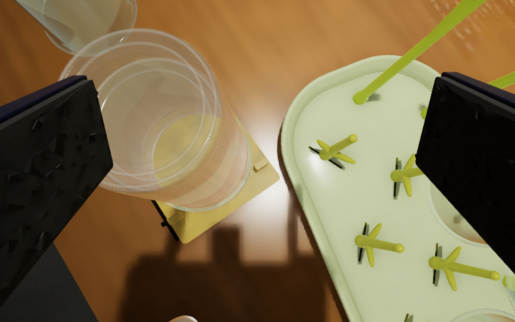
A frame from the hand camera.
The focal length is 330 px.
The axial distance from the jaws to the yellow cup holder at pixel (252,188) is 18 cm.
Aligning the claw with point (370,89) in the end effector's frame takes 9 cm to the right and 4 cm down.
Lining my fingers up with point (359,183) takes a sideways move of 9 cm to the right.
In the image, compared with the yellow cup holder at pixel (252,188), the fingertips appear higher.
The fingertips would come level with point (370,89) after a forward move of 18 cm.
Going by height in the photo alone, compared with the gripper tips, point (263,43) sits higher.
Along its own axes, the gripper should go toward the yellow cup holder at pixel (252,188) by 1 cm to the left and 13 cm down.
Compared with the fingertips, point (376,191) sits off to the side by 10 cm to the right.
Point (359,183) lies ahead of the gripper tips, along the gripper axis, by 16 cm.
